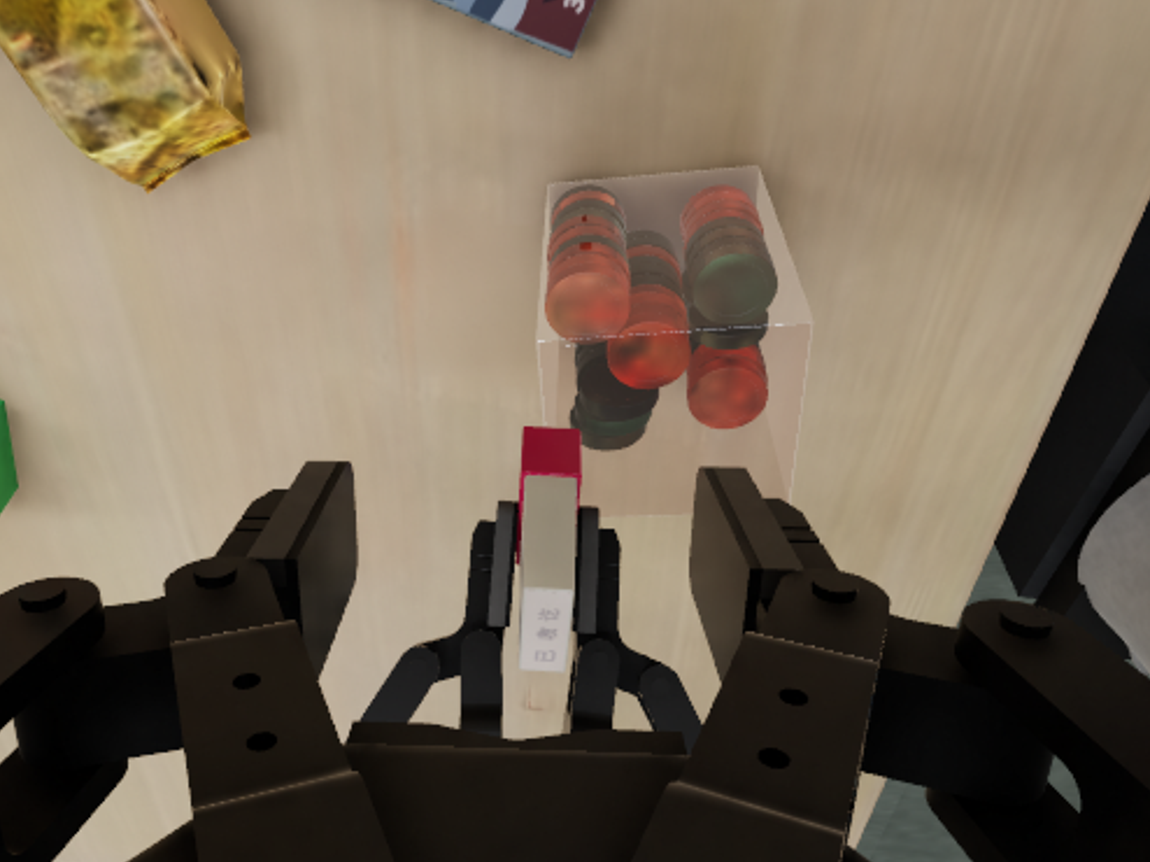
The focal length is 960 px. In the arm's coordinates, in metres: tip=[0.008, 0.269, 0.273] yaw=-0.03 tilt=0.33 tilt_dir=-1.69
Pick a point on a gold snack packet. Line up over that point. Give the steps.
Gold snack packet: pixel (80, 1)
Where the gripper would land: (554, 45)
Offset right in the picture ≈ -0.155 m
Offset up in the picture ≈ 0.021 m
Picture right, in the arm's axes = (cos(yaw), sin(yaw)) = (cos(-0.03), sin(-0.03)) = (1.000, -0.030)
Picture up, in the arm's axes = (-sin(yaw), cos(yaw)) = (0.030, 1.000)
Move = offset right × picture right + offset up × picture up = -0.155 × (1.000, -0.030) + 0.021 × (0.030, 1.000) = (-0.154, 0.026) m
Goal = tip + move = (0.008, 0.269) + (-0.154, 0.026) = (-0.146, 0.295) m
Length of the move = √((-0.154)² + 0.026²) = 0.156 m
Already lined up (within 0.02 m)? 0.156 ≥ 0.02, so no
